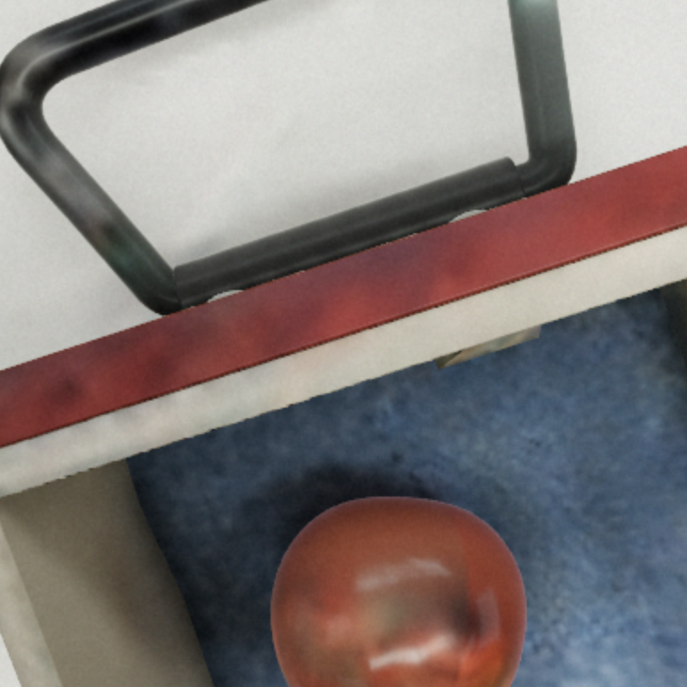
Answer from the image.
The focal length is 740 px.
estimated depth of the red tomato at (388, 620):
101 millimetres
depth at the spot at pixel (25, 24):
184 millimetres
foreground pick, the spot at pixel (171, 84) vs the spot at pixel (468, 258):
the spot at pixel (468, 258)
the spot at pixel (242, 388) distance from lens:
91 millimetres
the spot at pixel (315, 611) depth estimate:
105 millimetres
the spot at pixel (444, 114) depth from viewpoint:
176 millimetres
the spot at pixel (296, 324) observed depth:
90 millimetres
dist the spot at pixel (242, 388) to the red tomato at (388, 620):
39 millimetres
